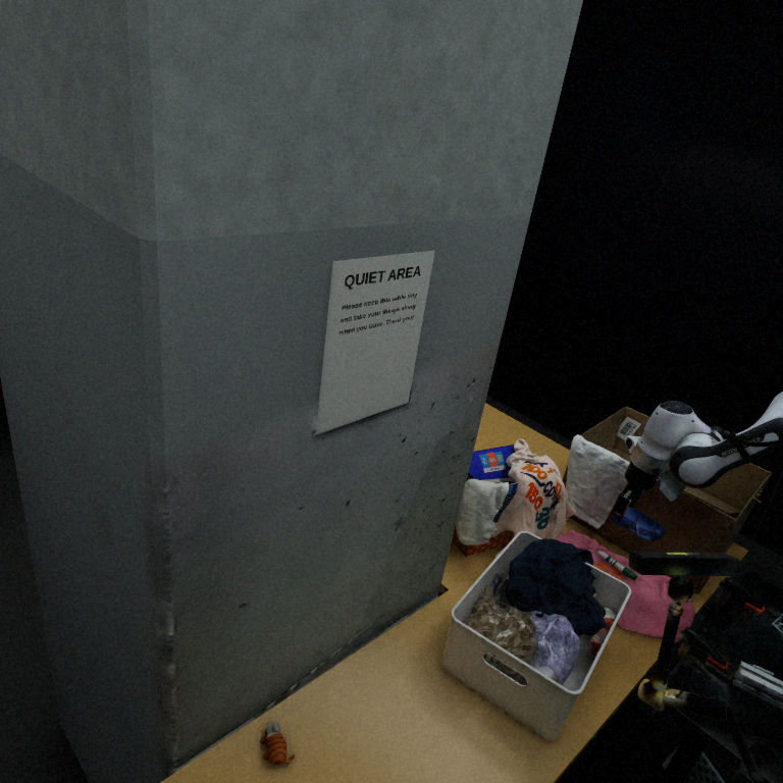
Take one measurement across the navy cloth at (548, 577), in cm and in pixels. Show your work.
True size ≈ 20.2 cm
Endpoints: (510, 561), (594, 597)
Size in the image = √((594 - 510)² + (597 - 561)²) = 91 px
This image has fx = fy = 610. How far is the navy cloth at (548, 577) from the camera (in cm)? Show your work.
Depth = focal length × true size / size in the image = 610 × 20.2 / 91 = 135.4 cm
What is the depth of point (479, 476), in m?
1.700
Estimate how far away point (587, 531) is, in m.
1.856
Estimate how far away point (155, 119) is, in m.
0.597
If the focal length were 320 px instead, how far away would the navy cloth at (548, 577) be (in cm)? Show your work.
Depth = focal length × true size / size in the image = 320 × 20.2 / 91 = 71.0 cm
